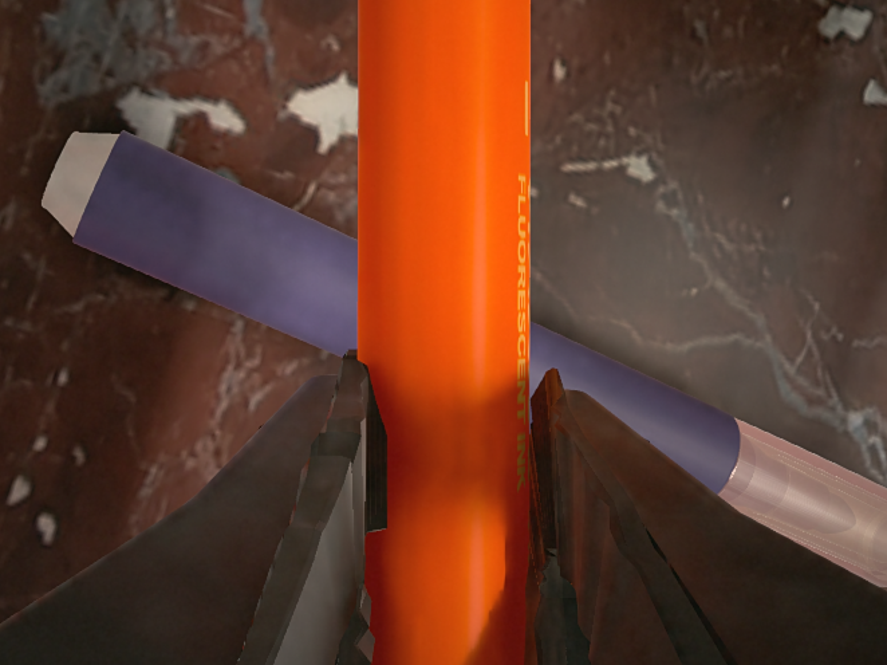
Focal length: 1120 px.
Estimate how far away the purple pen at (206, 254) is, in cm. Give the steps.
True span ≈ 1.5 cm
Edge pixels: (190, 293), (237, 183)
Span in the image = √((237 − 190)² + (293 − 183)²) = 120 px
Depth = focal length × true span ÷ span in the image = 1120 × 1.5 ÷ 120 = 14.0 cm
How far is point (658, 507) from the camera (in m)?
0.065
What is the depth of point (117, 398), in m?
0.150
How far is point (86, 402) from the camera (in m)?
0.149
